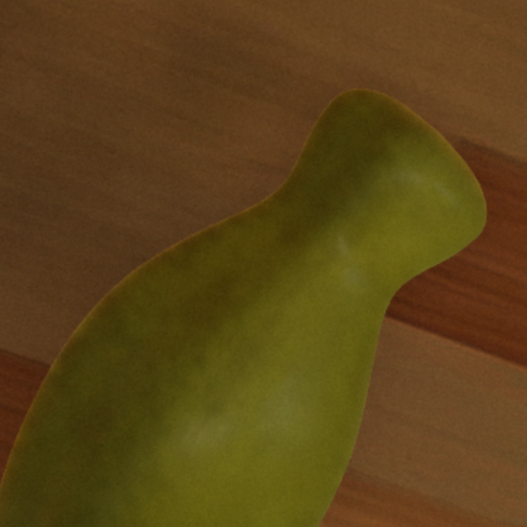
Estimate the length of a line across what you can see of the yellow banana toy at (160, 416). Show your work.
Physical span ≈ 2.7 cm
Edges: (49, 370), (336, 489)
Span in the image = √((336 - 49)² + (489 - 370)²) = 311 px
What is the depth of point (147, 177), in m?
0.135
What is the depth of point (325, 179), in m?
0.079
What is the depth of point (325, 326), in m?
0.079
